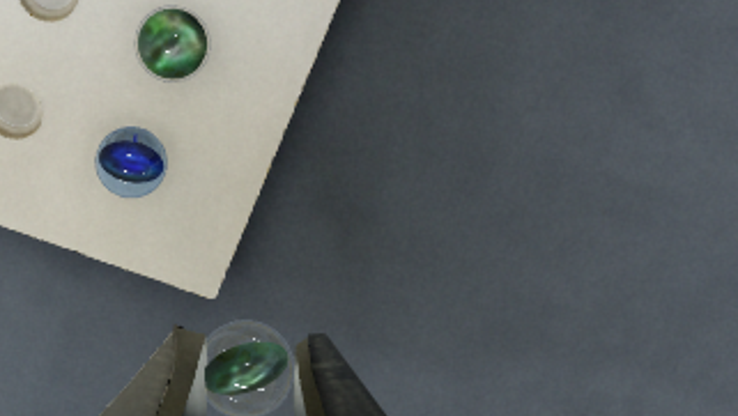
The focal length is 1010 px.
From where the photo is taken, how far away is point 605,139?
20.5 cm

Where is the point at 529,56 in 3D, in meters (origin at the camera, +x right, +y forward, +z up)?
(0.030, 0.197, 0.029)

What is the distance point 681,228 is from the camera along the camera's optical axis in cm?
21.4

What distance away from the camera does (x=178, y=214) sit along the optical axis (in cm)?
19.7

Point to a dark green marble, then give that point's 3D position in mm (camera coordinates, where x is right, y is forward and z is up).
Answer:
[173,31], at (-34, 173, 31)

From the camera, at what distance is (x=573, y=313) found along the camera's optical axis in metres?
0.220

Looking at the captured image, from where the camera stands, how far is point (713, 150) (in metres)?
0.207

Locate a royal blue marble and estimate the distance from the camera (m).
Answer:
[145,159], 0.182 m

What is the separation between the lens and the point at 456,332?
8.67 inches

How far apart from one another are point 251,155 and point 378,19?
0.114ft

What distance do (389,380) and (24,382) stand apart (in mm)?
82

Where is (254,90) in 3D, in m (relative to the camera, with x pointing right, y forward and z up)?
(-0.022, 0.188, 0.022)

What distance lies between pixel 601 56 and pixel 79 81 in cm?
9.8

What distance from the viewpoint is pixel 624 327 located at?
22.2 cm

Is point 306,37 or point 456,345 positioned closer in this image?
point 306,37

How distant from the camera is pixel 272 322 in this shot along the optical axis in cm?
21.6

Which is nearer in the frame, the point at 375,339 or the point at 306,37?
the point at 306,37

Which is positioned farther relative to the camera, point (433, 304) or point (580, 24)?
point (433, 304)
